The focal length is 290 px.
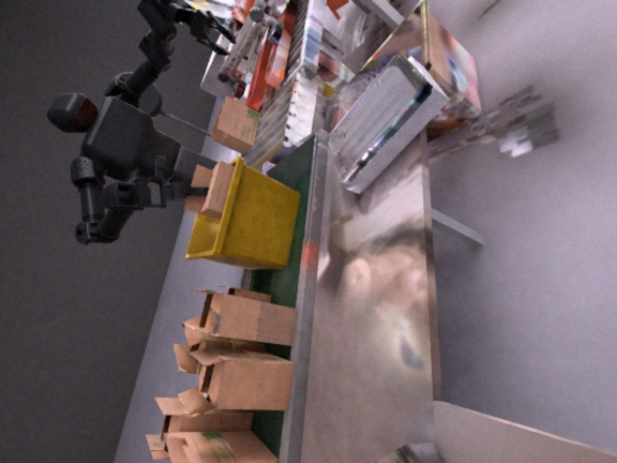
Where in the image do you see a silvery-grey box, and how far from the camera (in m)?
(372, 131), 0.834 m

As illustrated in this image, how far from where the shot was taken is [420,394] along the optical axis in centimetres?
58.6

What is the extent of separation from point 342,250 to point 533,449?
56.8cm

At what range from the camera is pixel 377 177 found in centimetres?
87.1

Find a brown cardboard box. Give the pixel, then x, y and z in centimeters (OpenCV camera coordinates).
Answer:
[213, 202], at (-32.3, -9.9, 93.4)

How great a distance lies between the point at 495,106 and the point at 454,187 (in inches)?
11.52

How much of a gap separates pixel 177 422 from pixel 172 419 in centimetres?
2.4

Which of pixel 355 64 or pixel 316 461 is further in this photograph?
pixel 355 64

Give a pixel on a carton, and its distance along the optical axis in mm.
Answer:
[253, 453], 789 mm

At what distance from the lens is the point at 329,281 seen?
0.906 m

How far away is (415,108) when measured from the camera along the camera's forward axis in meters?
0.728

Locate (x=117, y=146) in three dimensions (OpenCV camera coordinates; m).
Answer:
(-0.852, -0.378, 1.191)

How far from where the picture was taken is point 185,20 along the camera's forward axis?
953 mm

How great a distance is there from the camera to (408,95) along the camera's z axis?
75.1 cm

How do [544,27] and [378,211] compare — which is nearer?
[378,211]

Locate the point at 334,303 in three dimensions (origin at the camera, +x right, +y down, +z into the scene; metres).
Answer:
(0.071, 0.213, 0.857)

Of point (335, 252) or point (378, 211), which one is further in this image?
point (335, 252)

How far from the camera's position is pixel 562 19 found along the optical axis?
0.954 meters

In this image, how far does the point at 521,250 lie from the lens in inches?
33.61

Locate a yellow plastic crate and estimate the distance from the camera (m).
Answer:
(261,214), 1.018 m

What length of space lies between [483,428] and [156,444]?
35.55 inches

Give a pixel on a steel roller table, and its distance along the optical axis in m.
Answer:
(306, 99), 1.135 m
